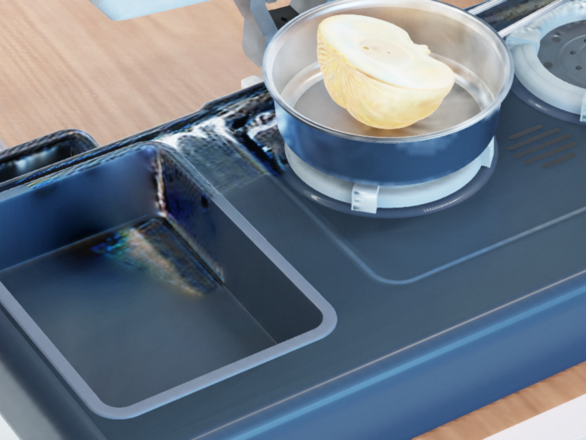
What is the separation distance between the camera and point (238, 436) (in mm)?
879

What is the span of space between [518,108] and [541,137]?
0.021 m

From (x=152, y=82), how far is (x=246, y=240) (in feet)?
0.569

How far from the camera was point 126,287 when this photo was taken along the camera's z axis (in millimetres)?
987

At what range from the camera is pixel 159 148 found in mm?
1001

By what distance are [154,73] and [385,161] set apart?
0.634 ft

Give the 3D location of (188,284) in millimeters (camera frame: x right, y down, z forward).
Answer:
(-42, 26, 989)

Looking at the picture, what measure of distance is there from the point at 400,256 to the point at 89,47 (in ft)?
0.790

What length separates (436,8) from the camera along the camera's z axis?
101.4 cm

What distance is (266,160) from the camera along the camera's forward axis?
3.283 feet

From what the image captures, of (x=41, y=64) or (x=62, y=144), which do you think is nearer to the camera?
(x=62, y=144)

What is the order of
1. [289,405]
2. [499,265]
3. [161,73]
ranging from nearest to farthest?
[289,405]
[499,265]
[161,73]

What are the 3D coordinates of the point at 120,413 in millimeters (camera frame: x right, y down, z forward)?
(-61, 68, 880)

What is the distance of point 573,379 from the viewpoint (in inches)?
37.79

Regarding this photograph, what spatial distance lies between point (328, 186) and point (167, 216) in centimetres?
7.6

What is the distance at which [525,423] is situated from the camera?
0.942m

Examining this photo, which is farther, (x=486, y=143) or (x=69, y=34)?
(x=69, y=34)

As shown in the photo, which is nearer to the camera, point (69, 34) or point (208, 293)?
point (208, 293)

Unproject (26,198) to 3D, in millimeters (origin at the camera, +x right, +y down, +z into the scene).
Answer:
(-105, -9, 980)

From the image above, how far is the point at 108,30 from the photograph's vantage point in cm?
114.3

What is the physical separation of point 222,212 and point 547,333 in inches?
5.32

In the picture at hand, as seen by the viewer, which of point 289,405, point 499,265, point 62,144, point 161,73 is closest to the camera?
point 289,405

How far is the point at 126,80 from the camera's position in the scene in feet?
3.650
